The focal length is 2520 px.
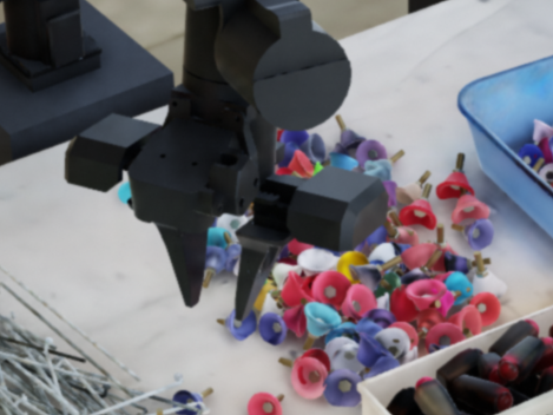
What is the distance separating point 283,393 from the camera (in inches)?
62.26

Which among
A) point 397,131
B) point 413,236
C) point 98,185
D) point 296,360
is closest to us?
point 98,185

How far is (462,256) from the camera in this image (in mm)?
1691

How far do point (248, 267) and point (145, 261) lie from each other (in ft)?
0.775

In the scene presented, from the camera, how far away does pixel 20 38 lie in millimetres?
1868

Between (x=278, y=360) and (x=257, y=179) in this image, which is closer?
(x=257, y=179)

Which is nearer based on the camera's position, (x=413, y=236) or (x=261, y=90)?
(x=261, y=90)

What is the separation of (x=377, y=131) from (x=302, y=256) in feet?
0.607

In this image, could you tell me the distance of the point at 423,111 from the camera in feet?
6.019

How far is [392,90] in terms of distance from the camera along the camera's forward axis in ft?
6.098

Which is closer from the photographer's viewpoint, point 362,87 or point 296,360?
point 296,360

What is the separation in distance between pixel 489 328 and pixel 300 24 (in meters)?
0.361

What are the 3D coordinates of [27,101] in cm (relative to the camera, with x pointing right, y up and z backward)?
(-18.4, 7.8, -186.4)

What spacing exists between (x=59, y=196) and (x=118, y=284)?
113 mm

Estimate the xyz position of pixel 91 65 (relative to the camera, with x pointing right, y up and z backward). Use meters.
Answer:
(-0.139, 0.107, -1.893)

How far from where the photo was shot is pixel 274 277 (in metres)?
1.653

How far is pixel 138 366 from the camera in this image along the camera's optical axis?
5.274 feet

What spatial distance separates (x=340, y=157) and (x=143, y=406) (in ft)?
0.870

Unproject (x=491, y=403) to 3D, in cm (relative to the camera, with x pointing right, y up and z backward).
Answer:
(12.8, -11.7, -149.9)

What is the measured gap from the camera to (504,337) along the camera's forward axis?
154.9 cm

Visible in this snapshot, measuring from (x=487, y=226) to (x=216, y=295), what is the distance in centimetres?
19.0

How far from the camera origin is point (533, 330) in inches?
61.10

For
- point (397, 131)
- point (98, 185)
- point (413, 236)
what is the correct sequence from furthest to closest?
point (397, 131) → point (413, 236) → point (98, 185)
